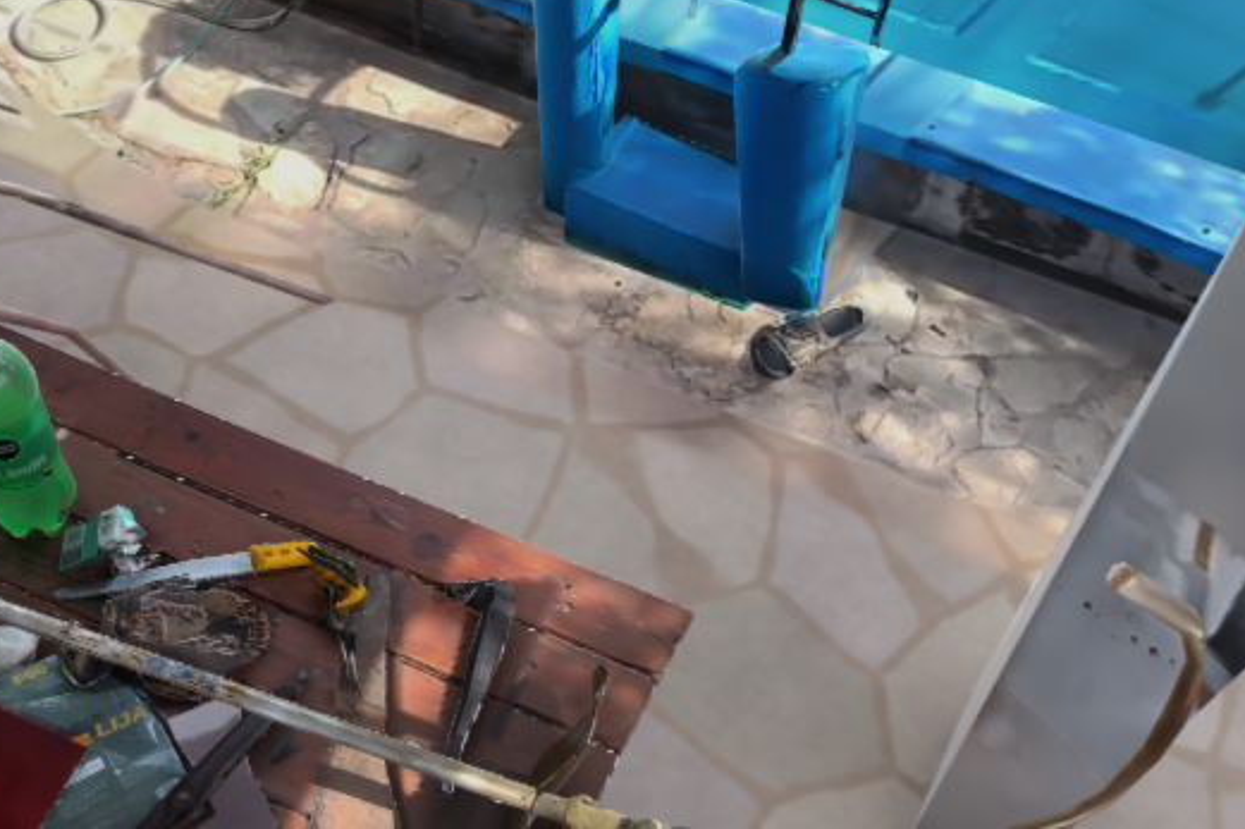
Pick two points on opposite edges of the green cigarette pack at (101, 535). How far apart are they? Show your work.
Physical size ≈ 9.7 cm
Opposite edges: (59, 557), (133, 520)
Size in pixels = sqrt((133 - 59)^2 + (557 - 520)^2) = 83 px
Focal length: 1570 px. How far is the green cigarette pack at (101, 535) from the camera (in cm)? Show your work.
Distance from the camera = focal length * physical size / size in pixels = 1570 * 9.7 / 83 = 183.5 cm
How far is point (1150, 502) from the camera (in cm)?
177.2
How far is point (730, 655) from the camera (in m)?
2.857
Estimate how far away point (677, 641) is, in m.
1.950
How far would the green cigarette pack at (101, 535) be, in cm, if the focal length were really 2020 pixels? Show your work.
Distance from the camera = focal length * physical size / size in pixels = 2020 * 9.7 / 83 = 236.1 cm
